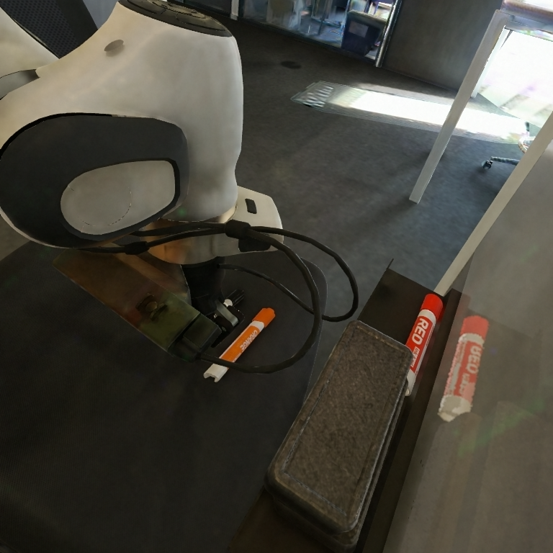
Compared with the whiteboard eraser at (358, 388), is the orange marker at (235, 349) closer to the camera?
=> no
How far are point (255, 448) and the orange marker at (235, 349) from each other?
=> 11.8cm or so.
If I'm looking through this camera, how far away is point (223, 360)?
=> The depth is 27.4cm.
What's the camera depth reading for point (55, 368)?
=> Point (55, 368) sits about 43.3cm away.
